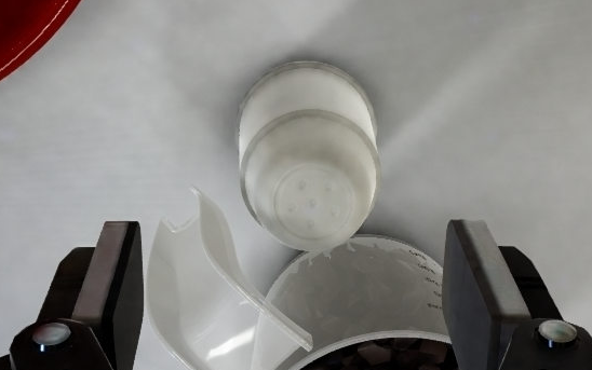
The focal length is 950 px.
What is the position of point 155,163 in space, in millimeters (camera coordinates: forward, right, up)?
(306, -46, 7)

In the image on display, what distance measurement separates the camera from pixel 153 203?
1.019ft

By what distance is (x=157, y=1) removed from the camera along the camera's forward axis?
0.290 m

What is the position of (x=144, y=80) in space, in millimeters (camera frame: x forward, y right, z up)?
(298, -48, 33)

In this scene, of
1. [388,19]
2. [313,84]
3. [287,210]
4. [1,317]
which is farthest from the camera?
[1,317]

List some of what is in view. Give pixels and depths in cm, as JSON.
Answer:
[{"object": "small white shaker", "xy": [293, 151], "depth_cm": 23.4}]

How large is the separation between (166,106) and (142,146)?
1.6 centimetres

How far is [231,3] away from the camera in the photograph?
0.956ft

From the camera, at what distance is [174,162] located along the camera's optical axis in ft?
1.006

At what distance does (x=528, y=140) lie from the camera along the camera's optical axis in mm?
308

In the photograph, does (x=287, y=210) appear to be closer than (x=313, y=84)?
Yes

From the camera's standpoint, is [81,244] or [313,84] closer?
[313,84]

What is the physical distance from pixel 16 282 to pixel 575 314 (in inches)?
7.44

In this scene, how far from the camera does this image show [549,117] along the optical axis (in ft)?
1.005

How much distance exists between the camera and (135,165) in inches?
12.06

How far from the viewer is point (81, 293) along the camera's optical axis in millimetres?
155

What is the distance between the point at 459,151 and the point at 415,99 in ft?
0.075

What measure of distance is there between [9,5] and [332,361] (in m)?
0.145
